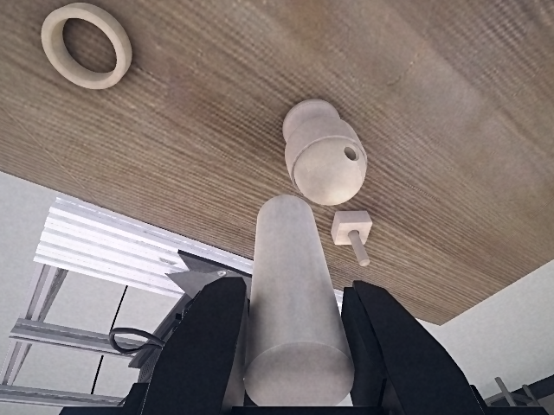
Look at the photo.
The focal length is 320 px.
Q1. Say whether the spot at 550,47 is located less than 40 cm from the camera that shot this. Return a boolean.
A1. True

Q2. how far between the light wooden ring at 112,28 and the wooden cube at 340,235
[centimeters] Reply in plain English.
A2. About 22.3 cm, straight-line.

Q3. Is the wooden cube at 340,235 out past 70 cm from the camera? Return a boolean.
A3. False

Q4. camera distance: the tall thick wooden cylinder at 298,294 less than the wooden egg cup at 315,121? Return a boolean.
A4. True

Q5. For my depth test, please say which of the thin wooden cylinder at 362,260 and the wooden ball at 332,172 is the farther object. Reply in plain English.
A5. the thin wooden cylinder

